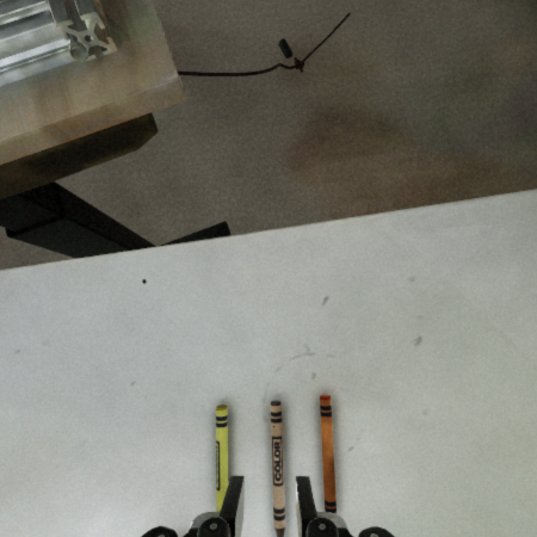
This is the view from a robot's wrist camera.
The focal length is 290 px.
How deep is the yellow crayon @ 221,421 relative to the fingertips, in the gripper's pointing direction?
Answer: Approx. 1.5 inches.
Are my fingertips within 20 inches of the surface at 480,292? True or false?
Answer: True.
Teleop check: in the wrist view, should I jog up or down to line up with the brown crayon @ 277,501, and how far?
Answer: 1.0 inches down.
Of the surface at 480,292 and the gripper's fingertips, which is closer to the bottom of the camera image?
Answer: The gripper's fingertips.
